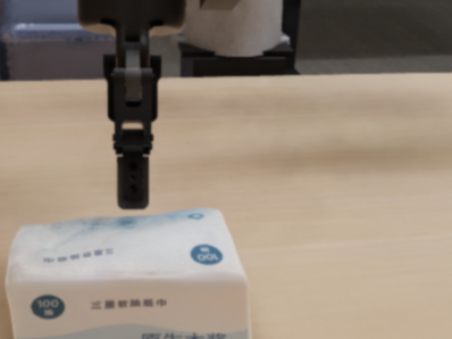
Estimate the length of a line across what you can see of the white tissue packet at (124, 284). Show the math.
True size: about 14.7 cm
Edge pixels: (5, 286), (247, 282)
Size in pixels = sqrt((247 - 5)^2 + (286 - 282)^2) = 242 px
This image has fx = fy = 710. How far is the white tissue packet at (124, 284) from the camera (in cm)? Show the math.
Depth = focal length * true size / size in pixels = 710 * 14.7 / 242 = 43.1 cm
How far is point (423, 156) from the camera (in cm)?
78.7
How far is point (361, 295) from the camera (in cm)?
55.4
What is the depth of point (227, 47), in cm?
104.5
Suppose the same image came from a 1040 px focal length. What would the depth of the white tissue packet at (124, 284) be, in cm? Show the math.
Depth = focal length * true size / size in pixels = 1040 * 14.7 / 242 = 63.2 cm
